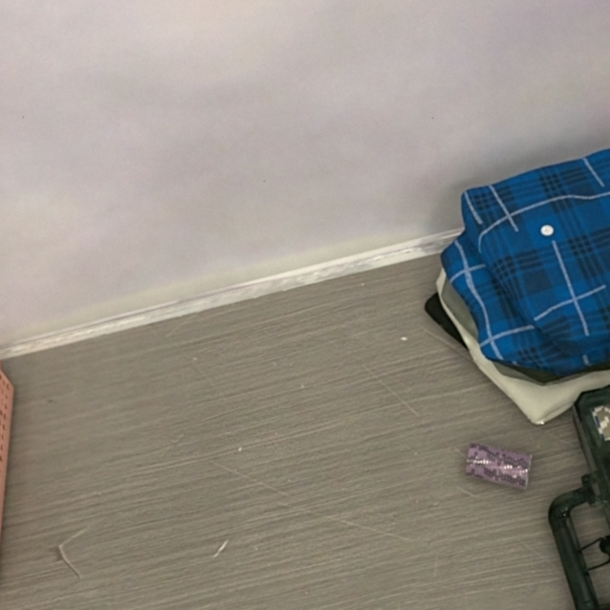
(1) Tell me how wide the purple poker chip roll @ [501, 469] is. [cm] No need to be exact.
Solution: About 4 centimeters.
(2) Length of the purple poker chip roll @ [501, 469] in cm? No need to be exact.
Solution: About 7 centimeters.
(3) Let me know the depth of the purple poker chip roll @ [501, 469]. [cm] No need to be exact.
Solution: About 108 centimeters.
